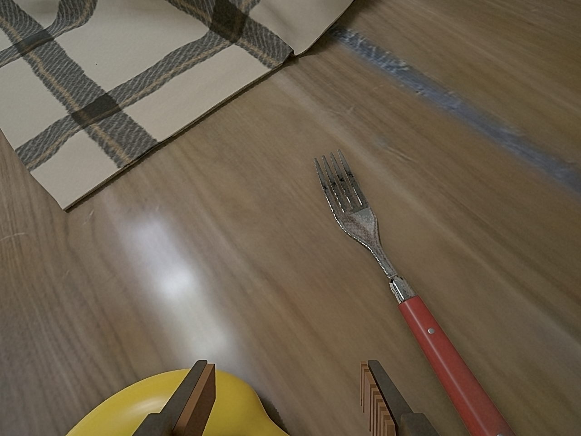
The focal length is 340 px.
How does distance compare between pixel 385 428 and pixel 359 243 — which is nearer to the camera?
pixel 385 428

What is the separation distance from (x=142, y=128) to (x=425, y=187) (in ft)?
0.77

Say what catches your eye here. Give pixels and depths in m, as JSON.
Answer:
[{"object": "red-handled fork", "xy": [480, 417], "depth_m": 0.153}]

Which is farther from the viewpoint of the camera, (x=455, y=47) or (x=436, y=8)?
(x=436, y=8)

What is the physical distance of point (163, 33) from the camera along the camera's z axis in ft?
1.20

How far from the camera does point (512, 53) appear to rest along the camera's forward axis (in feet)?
0.96

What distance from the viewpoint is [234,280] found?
21.8cm

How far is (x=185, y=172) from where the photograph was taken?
10.58 inches

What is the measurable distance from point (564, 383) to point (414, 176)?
141mm

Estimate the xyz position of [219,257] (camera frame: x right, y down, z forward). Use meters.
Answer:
(-0.047, 0.026, 0.228)

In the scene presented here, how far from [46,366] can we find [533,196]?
32.0cm

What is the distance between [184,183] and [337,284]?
14.0 cm

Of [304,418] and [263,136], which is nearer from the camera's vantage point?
[304,418]

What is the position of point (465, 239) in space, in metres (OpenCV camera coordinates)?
(0.109, 0.013, 0.213)

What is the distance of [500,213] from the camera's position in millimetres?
219

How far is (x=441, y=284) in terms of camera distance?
0.659ft

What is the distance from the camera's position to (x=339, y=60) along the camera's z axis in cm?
31.5

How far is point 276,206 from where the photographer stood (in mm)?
243
